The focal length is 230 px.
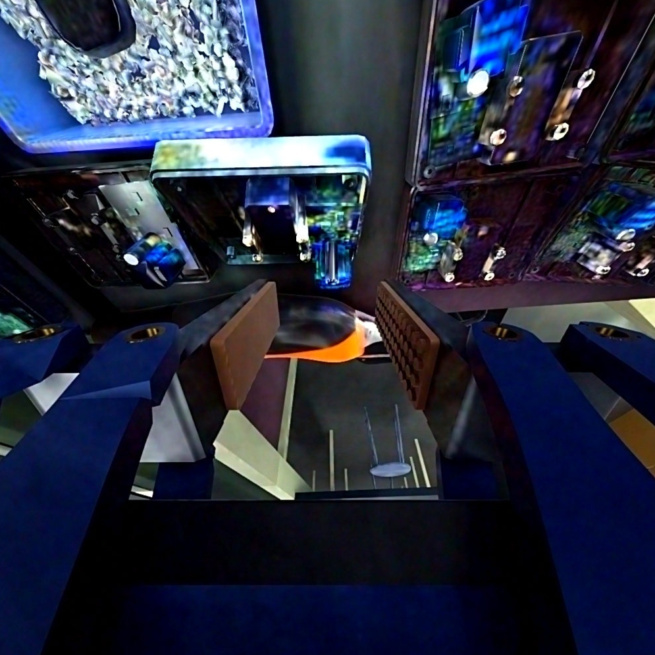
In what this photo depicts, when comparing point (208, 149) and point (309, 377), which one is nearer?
point (208, 149)

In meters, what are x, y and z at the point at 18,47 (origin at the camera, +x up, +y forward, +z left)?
(0.119, 0.098, 0.132)

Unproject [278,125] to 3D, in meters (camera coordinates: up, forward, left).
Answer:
(0.109, 0.124, 0.027)

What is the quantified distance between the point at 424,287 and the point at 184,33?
0.180m

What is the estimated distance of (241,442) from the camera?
55.7cm

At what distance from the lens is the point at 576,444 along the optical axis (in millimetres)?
19

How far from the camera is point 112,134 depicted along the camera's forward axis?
0.100 metres

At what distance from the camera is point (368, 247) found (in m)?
0.172

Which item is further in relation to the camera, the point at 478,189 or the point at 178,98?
the point at 478,189

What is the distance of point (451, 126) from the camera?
0.111 meters

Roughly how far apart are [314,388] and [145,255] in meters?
1.684

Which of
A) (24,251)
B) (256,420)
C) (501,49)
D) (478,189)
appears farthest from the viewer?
(256,420)

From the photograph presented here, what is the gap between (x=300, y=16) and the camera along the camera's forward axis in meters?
0.100

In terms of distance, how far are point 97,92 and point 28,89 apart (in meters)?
0.026

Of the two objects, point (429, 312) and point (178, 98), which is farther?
point (178, 98)

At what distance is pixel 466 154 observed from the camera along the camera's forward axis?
11.8 centimetres

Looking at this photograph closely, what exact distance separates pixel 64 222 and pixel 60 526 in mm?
183

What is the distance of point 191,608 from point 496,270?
0.217 metres

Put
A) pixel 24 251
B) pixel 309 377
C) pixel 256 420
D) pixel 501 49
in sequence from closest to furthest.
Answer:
pixel 501 49
pixel 24 251
pixel 256 420
pixel 309 377

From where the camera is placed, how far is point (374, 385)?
1.696m

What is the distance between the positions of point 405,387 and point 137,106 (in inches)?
6.73

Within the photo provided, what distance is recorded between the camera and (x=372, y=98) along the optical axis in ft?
0.385

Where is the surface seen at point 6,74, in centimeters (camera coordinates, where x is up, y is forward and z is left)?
(10.4, 9.5, 13.3)
